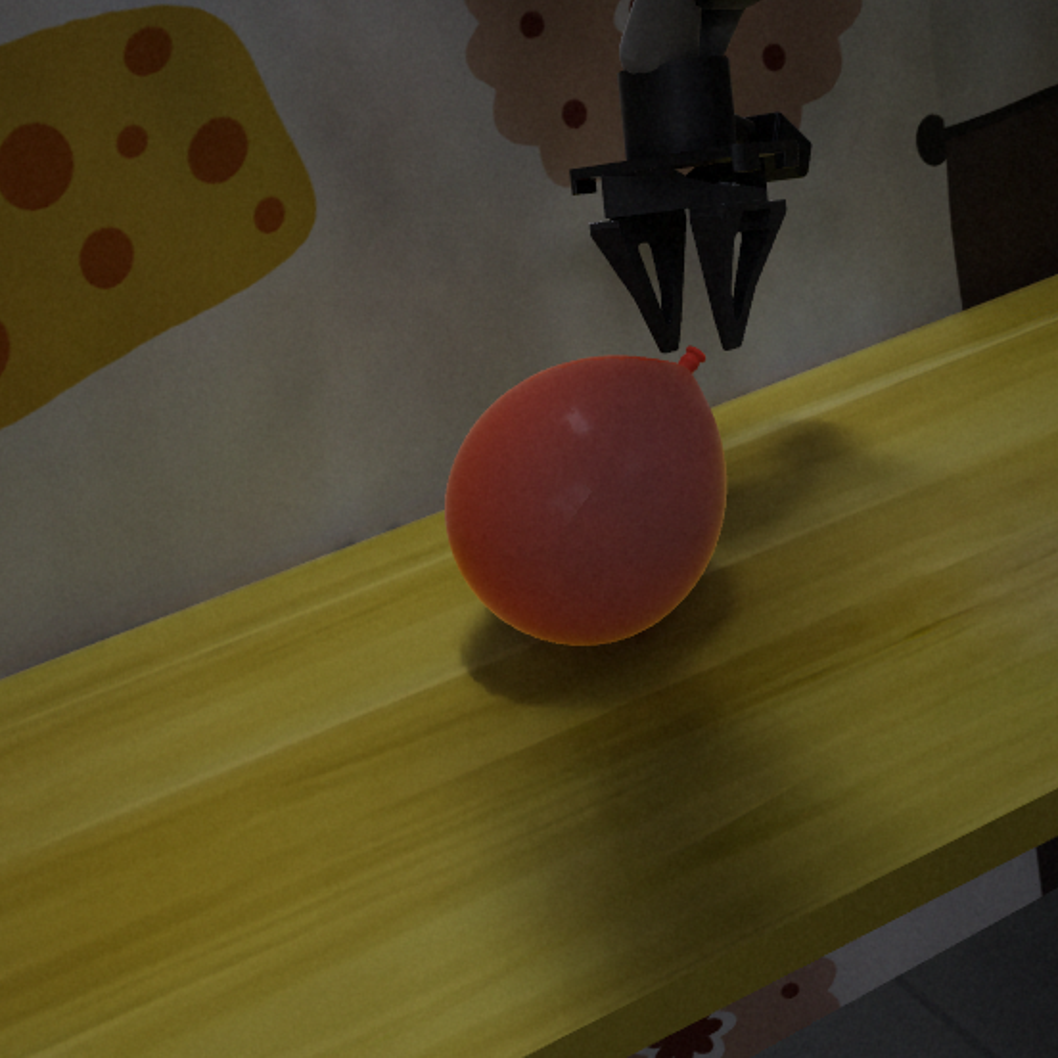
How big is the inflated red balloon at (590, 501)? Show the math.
True size ≈ 13.3 cm
Edges: (446, 530), (726, 474)
Size in pixels = sqrt((726 - 446)^2 + (530 - 474)^2) = 286 px
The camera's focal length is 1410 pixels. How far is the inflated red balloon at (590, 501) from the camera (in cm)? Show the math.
Depth = focal length * true size / size in pixels = 1410 * 13.3 / 286 = 65.6 cm
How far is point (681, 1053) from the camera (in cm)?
107.0
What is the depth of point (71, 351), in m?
0.783
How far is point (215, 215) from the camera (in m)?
0.784
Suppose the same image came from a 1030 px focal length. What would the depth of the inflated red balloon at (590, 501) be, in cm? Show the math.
Depth = focal length * true size / size in pixels = 1030 * 13.3 / 286 = 47.9 cm
